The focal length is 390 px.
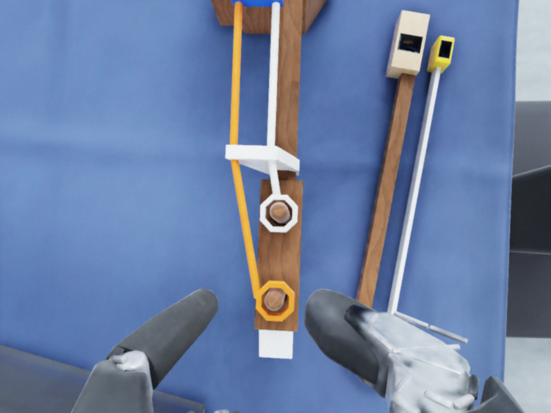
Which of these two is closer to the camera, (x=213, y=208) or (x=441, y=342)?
(x=441, y=342)

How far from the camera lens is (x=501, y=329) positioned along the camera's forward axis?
0.805ft

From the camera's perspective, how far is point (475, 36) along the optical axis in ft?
0.856

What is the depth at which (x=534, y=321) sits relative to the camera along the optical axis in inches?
31.74

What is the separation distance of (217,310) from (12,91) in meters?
0.245

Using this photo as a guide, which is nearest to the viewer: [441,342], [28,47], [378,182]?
[441,342]

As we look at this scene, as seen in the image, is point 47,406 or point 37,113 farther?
point 37,113

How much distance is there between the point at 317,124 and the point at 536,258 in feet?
2.550

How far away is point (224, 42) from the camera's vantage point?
10.63 inches

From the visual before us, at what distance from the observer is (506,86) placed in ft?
0.844

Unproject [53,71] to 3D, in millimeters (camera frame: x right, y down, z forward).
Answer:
(-158, -96, 276)

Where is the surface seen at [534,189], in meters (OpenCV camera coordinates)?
(0.450, -0.029, 0.676)

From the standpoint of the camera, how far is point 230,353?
0.253 meters

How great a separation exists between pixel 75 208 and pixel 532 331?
0.899m

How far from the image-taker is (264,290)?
0.533 ft

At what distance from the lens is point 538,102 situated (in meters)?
0.847

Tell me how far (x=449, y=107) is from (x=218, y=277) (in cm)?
19.1
